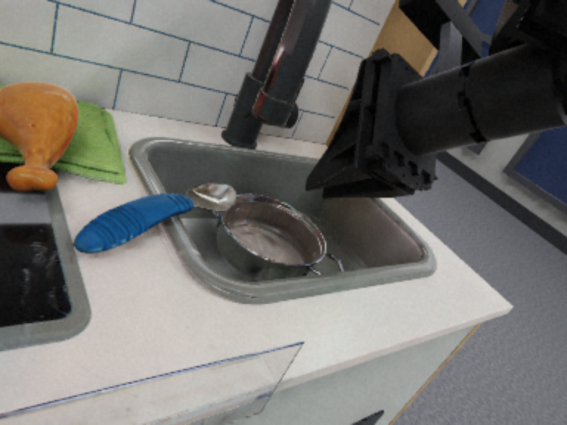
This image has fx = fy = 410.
> How far from the camera would you say the blue handled spoon at <101, 227> is? Round it.
22 cm
> From where the camera stands, is pixel <442, 315> or the drumstick at <5, 114> closer?
the drumstick at <5, 114>
> Relative to the camera, is pixel <294, 146> nearer than the tap spout at <278, 73>? Reply YES or NO.
NO
